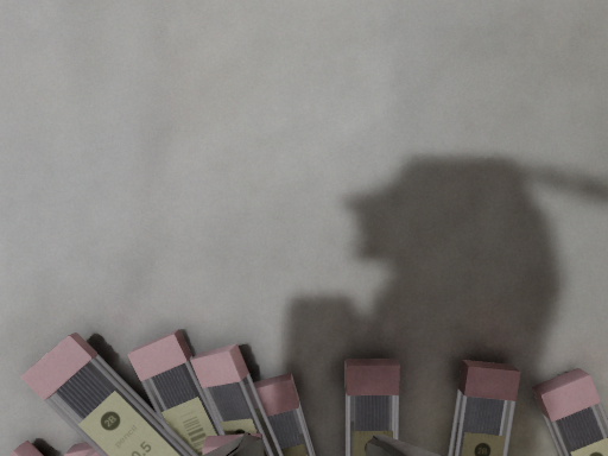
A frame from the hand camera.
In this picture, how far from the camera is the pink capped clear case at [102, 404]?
~10.6 cm

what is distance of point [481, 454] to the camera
~11.3 cm

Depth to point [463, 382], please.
~11.2 cm

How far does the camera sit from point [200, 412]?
~11.3 cm

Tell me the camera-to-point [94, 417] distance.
~10.5 cm

